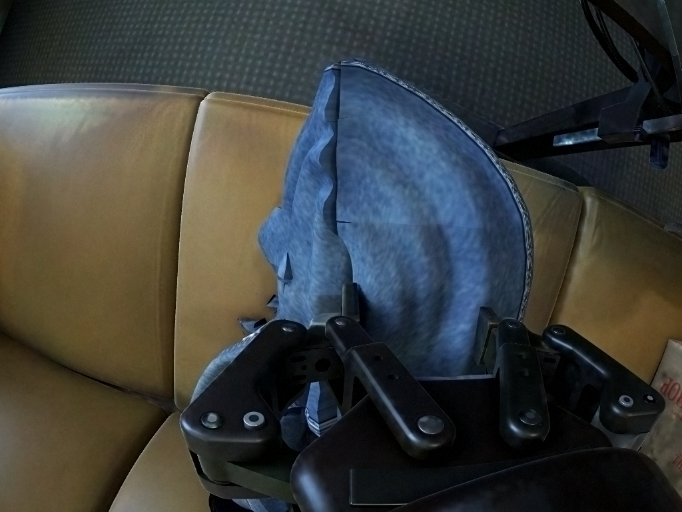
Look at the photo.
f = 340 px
### If I'm looking through this camera, how far away is the spot at (x=478, y=458)?
(a) 3.5 cm
(b) 6.3 cm
(b) 6.3 cm

### Now find how far the spot at (x=298, y=407) is from the spot at (x=461, y=371).
(a) 37.5 cm
(b) 20.5 cm
(b) 20.5 cm

### Would you say the spot at (x=298, y=407) is behind the spot at (x=265, y=147), depth-wise, from the camera's view?
(a) Yes
(b) No
(b) No

